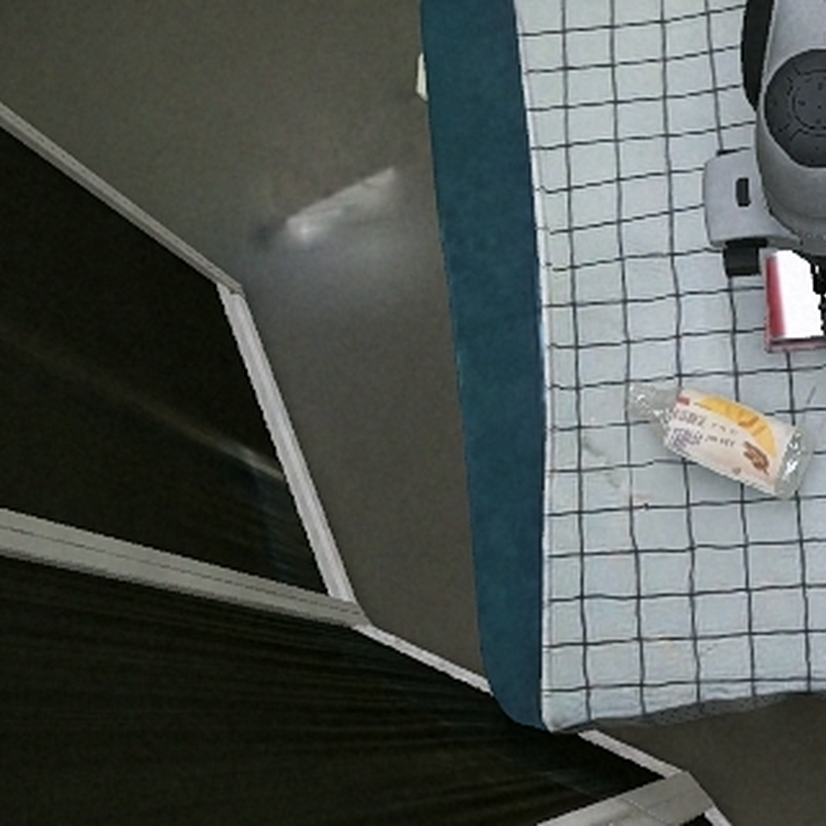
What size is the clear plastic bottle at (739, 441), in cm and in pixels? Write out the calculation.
Actual span ≈ 16.9 cm
Edges: (625, 394), (805, 469)
Apparent span = sqrt((805 - 625)^2 + (469 - 394)^2) = 195 px
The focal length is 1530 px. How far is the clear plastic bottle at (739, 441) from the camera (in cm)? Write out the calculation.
Depth = focal length * actual span / apparent span = 1530 * 16.9 / 195 = 132.6 cm
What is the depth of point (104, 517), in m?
1.35
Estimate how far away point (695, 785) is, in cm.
186.4
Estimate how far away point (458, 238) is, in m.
1.41
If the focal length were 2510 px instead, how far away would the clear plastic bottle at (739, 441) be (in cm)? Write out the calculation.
Depth = focal length * actual span / apparent span = 2510 * 16.9 / 195 = 217.5 cm
